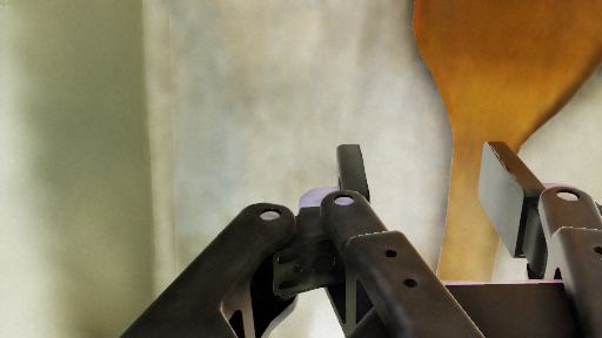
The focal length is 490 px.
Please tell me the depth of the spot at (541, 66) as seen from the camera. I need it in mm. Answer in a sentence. The range from the camera to the spot at (541, 66) is 178 millimeters.
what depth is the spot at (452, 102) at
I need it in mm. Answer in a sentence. In camera coordinates, the spot at (452, 102) has a depth of 191 millimeters.
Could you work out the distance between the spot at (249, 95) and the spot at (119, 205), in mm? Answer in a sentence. Taking depth into account, the spot at (249, 95) and the spot at (119, 205) are 75 millimeters apart.
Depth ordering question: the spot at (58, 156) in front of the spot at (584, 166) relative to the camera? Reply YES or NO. YES
